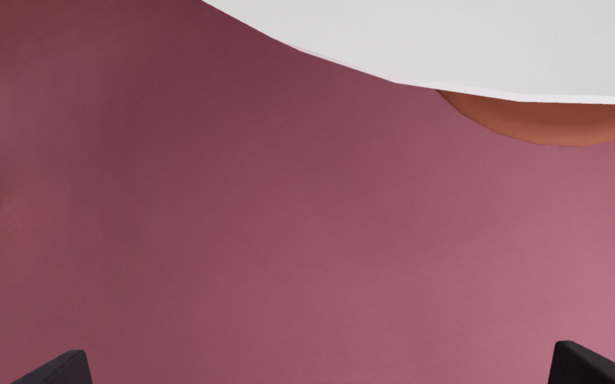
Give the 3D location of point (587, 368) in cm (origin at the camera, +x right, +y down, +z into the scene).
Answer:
(4.6, 2.9, 9.6)

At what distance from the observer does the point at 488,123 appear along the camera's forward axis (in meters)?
1.112

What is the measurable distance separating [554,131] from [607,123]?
0.091 metres

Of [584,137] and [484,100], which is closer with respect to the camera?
[584,137]

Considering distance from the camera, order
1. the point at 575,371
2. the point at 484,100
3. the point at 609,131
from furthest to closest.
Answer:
the point at 484,100, the point at 609,131, the point at 575,371

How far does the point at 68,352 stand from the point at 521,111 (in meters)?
1.099

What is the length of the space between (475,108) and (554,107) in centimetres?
14.1

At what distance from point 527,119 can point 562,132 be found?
0.066 meters

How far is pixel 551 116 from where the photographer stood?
1.076 metres

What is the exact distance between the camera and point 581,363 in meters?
0.098

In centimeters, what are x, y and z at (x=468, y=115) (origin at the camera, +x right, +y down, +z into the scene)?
(31.5, -15.0, 113.5)

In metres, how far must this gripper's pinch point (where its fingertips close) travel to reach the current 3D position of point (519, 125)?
1.064

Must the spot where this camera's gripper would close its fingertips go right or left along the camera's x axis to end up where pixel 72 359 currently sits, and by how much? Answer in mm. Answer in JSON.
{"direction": "left", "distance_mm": 45}

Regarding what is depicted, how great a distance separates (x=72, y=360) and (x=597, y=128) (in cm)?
111.1

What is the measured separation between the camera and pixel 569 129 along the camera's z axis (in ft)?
3.475

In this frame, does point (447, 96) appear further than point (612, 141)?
Yes

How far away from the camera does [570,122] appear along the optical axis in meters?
1.062

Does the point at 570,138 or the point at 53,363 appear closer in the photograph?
the point at 53,363

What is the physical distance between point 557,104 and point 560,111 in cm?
1.7

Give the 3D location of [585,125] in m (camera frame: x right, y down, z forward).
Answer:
(0.506, -0.122, 1.054)

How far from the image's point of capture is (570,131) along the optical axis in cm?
105.8

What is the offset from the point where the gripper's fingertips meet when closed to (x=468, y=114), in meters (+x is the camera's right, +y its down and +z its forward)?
(0.312, -0.187, 1.021)

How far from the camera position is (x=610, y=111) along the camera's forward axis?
1052mm

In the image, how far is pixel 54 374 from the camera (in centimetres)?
9.7

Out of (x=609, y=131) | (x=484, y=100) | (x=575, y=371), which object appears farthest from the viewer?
(x=484, y=100)

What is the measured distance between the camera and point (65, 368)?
0.101 m

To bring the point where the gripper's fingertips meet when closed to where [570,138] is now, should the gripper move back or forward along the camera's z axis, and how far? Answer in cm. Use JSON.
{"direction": "forward", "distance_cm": 94.6}
